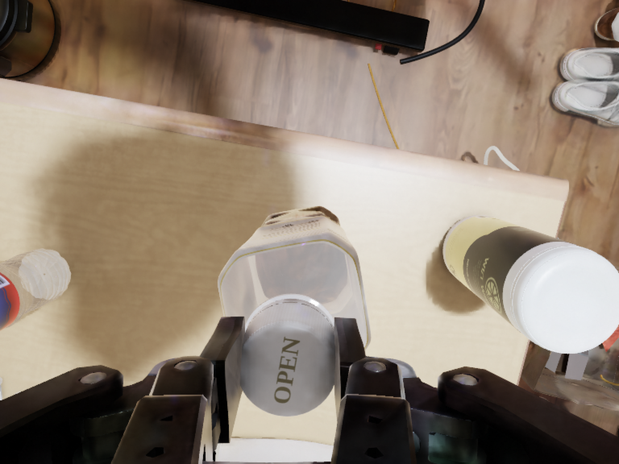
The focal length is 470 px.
Question: distance from the clear plastic bottle near (49,279) to the white shoe near (573,61)?
Answer: about 1.29 m

Question: Find the distance between point (176,30) and point (617,406).
Answer: about 1.44 m

Question: For this image, determine the depth of the white shoe near (573,61).
Answer: about 1.21 m

